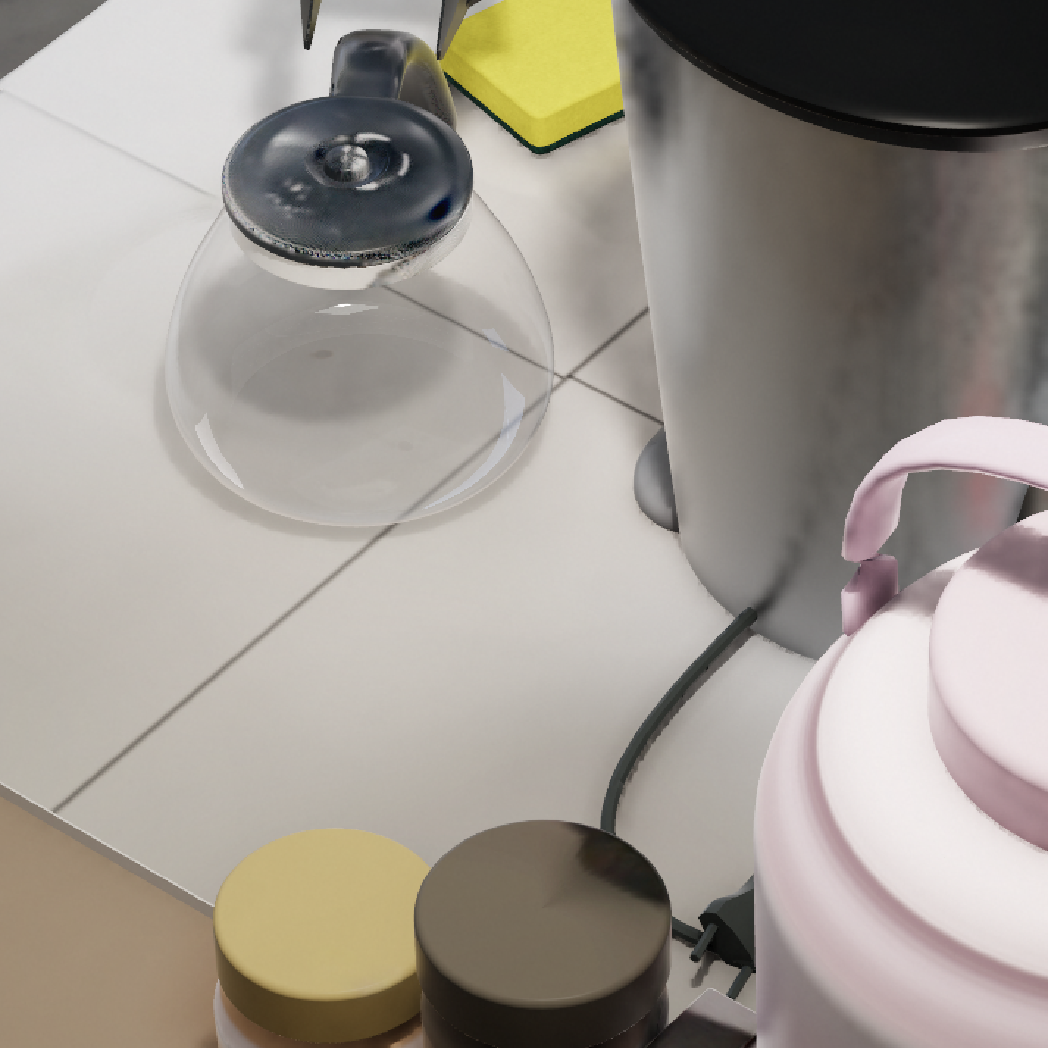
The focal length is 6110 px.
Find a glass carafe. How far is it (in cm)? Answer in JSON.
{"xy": [369, 219], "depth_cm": 230.6}
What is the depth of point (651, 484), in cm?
236.6
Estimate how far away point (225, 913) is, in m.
2.074
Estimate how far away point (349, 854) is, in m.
2.093
